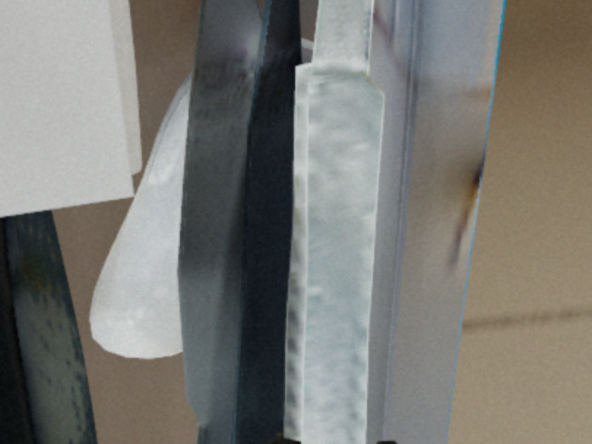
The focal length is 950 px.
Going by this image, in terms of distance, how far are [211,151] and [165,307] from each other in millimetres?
36

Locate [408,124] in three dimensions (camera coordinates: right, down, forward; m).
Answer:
(0.014, -0.012, 0.122)

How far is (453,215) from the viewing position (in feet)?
0.423

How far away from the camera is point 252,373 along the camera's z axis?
164 millimetres

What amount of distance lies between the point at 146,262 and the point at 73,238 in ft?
0.048

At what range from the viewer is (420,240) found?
130 mm

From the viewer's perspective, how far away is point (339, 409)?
0.132m

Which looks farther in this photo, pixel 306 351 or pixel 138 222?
pixel 138 222

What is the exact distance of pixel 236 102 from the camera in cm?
13.9

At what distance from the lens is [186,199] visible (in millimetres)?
144

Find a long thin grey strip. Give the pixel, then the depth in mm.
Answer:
(342,121), 109 mm

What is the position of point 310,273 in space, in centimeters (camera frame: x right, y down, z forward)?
(0.2, 0.7, 12.1)

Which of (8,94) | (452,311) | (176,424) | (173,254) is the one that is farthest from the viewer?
(176,424)

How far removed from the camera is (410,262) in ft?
0.432

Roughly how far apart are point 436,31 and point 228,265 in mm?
56

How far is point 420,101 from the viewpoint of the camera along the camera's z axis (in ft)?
0.391

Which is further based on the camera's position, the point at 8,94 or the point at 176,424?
the point at 176,424

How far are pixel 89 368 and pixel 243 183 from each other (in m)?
0.058
